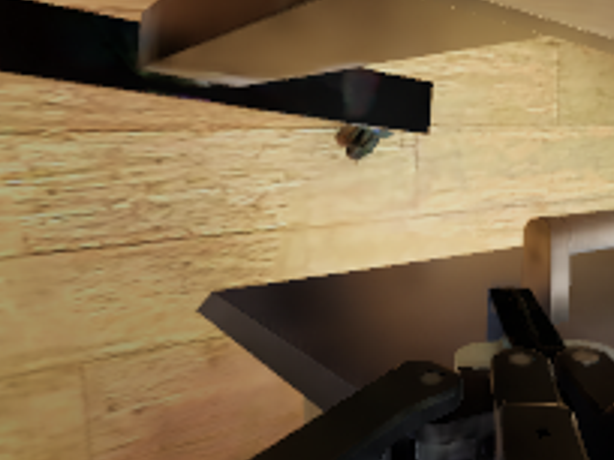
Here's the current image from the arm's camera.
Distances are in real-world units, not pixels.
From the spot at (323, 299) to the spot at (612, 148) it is 105.7 cm.
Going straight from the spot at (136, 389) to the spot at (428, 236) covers 46.7 cm.
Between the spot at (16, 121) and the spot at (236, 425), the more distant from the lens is the spot at (236, 425).
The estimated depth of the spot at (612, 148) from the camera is 113.7 cm.
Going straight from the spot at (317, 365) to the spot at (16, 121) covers 66.3 cm.
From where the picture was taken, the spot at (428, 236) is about 99.8 cm away.
